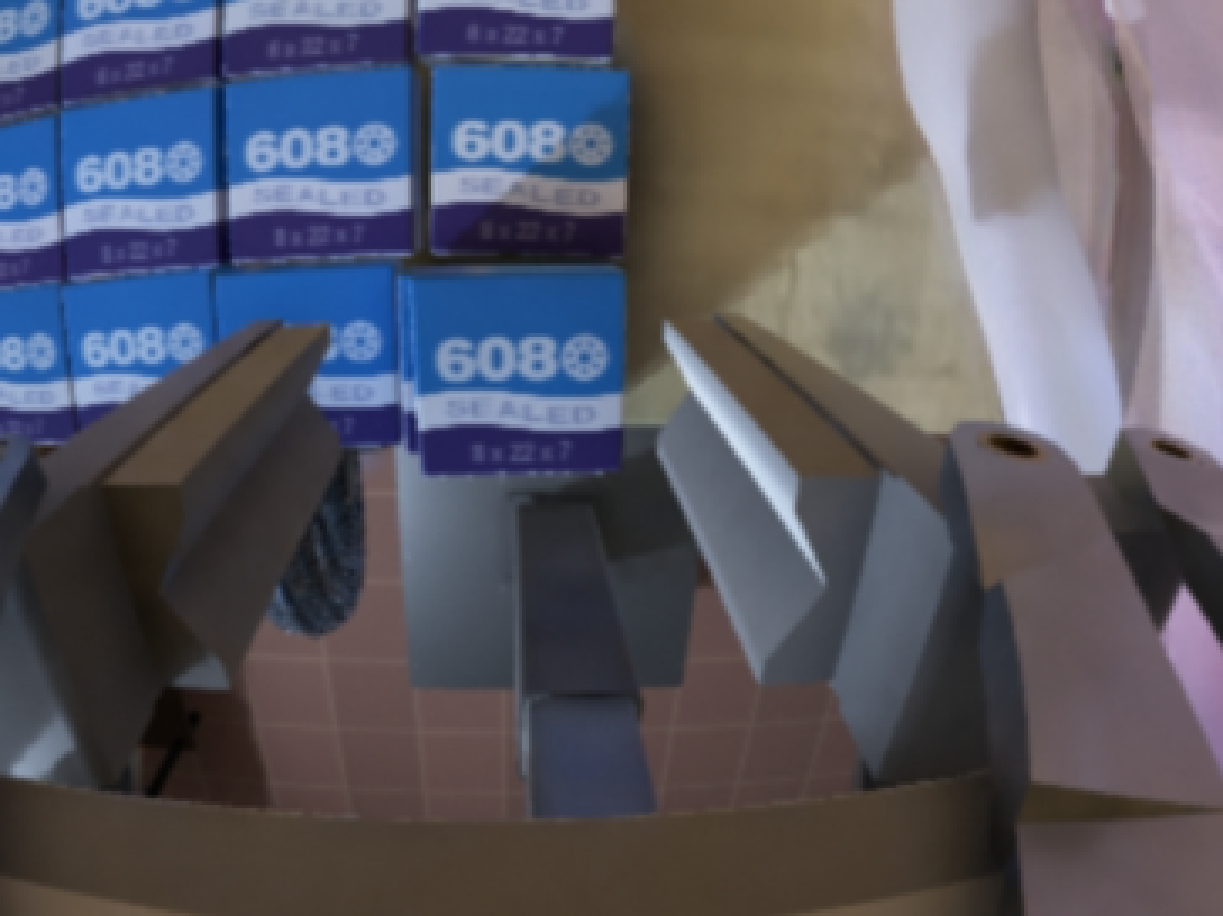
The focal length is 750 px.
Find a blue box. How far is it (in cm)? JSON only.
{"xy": [517, 399], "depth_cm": 12.7}
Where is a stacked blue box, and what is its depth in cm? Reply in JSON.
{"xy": [550, 176], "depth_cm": 12.6}
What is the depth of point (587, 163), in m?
0.12
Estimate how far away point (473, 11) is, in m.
0.12
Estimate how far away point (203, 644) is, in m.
0.06
